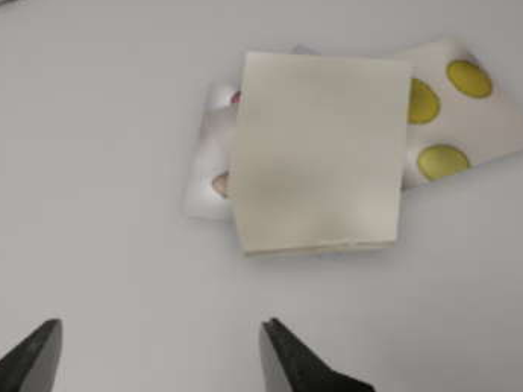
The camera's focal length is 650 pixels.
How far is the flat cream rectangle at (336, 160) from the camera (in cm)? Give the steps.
True span ≈ 7.1 cm
Endpoints: (232, 154), (402, 164)
Span in pixels = √((402 − 232)² + (164 − 154)²) = 170 px
Distance = focal length × true span / span in pixels = 650 × 7.1 / 170 = 27.1 cm
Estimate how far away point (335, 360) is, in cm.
24.0
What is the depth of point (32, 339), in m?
0.119
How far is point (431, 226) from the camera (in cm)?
26.9
